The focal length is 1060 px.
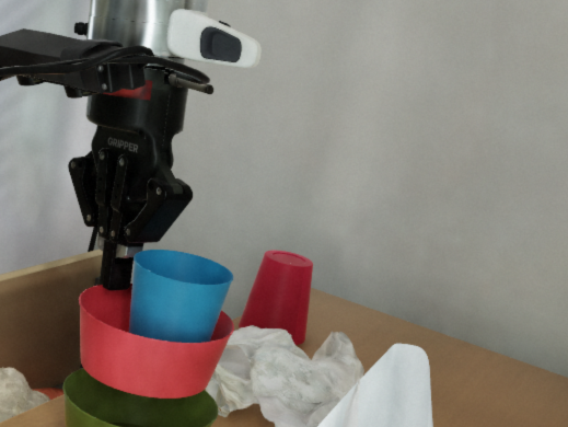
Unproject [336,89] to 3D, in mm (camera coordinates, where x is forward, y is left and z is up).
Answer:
(1406, -70, 165)

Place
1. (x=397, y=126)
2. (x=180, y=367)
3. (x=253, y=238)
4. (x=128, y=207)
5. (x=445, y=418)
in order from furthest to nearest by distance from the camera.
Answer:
(x=253, y=238), (x=397, y=126), (x=445, y=418), (x=128, y=207), (x=180, y=367)

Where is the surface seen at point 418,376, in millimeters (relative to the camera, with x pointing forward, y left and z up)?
(513, -65, -79)

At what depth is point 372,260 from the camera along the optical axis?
1411 mm

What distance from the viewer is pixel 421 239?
54.20 inches

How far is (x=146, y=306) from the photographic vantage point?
751 mm

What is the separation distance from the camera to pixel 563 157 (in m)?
1.284

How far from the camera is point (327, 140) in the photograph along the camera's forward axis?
1.420m

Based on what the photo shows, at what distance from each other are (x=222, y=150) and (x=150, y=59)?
84.9 cm

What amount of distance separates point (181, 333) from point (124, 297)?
0.099 m

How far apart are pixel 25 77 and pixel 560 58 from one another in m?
0.735

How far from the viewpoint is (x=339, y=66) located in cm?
140.0

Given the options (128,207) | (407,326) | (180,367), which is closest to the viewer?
(180,367)

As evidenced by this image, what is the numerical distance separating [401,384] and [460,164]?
847mm

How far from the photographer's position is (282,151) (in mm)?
1452

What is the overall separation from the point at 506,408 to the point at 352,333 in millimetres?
206

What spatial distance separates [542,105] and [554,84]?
1.12 inches

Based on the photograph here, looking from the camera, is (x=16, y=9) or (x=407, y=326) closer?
(x=407, y=326)

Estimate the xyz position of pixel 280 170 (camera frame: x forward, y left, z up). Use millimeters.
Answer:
(1457, 5, 60)

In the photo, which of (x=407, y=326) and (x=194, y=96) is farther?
(x=194, y=96)

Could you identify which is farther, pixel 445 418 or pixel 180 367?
pixel 445 418

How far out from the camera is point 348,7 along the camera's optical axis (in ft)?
4.543

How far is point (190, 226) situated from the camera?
1.533m
